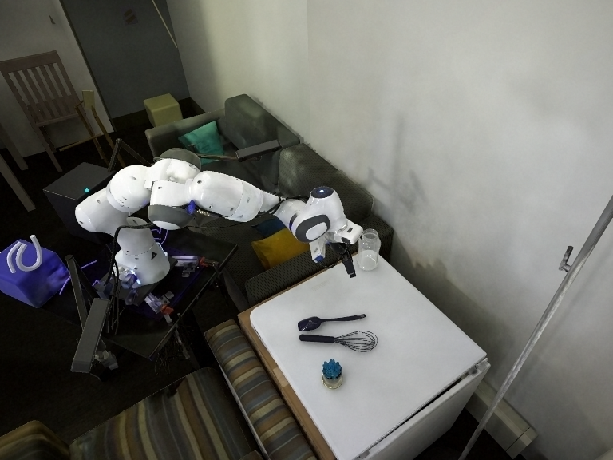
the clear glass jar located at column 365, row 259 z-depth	1.51m
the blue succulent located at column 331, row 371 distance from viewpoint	1.18m
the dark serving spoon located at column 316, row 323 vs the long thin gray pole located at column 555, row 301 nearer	The long thin gray pole
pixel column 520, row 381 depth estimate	1.49m
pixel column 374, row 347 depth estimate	1.31m
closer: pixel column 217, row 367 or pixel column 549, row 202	Pixel column 549, row 202
